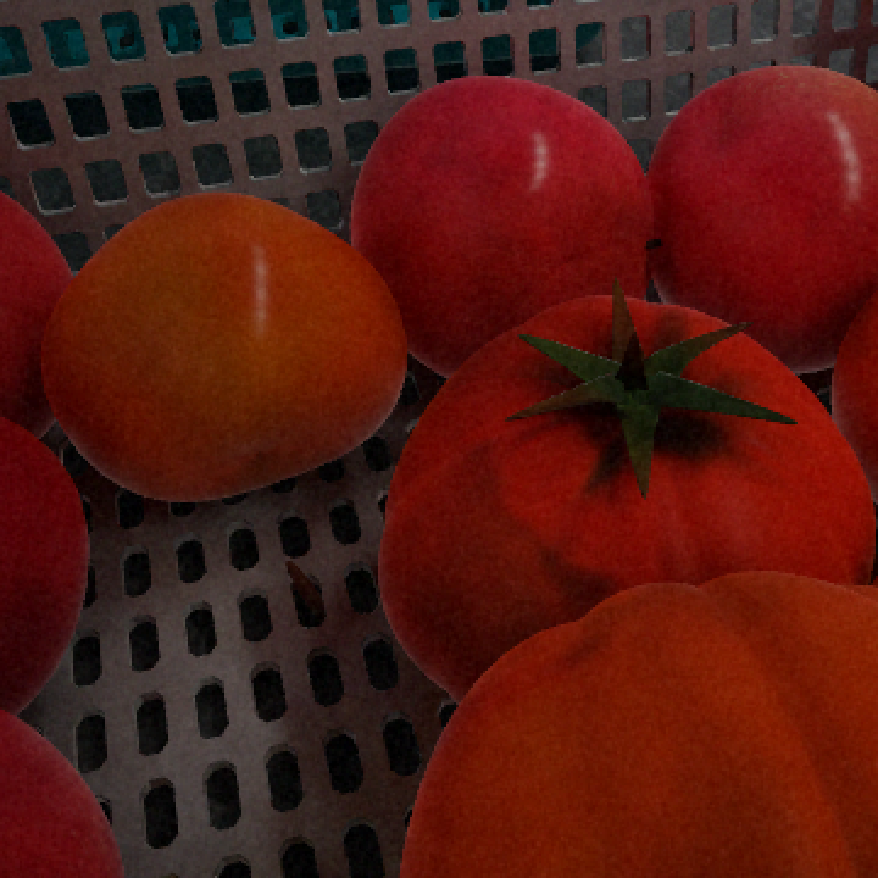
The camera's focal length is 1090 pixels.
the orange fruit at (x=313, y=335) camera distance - 17.8 centimeters
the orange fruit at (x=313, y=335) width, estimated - 5.9 centimeters
